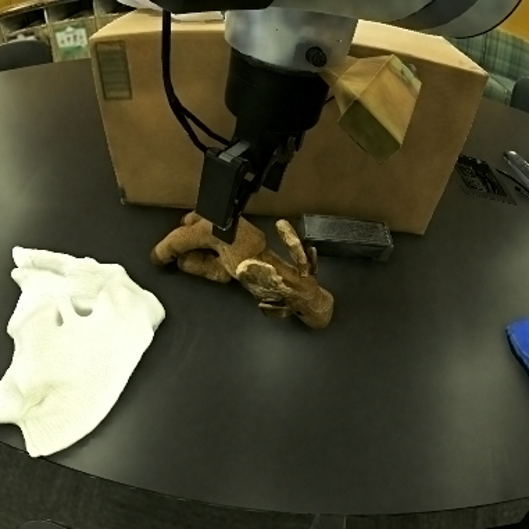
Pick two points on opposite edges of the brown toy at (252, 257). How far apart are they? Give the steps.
True span ≈ 18.9 cm
Edges: (180, 224), (330, 293)
Span in pixels = sqrt((330 - 180)^2 + (293 - 224)^2) = 165 px
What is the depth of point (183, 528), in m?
0.79
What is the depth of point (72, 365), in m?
0.33
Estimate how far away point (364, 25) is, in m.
0.37
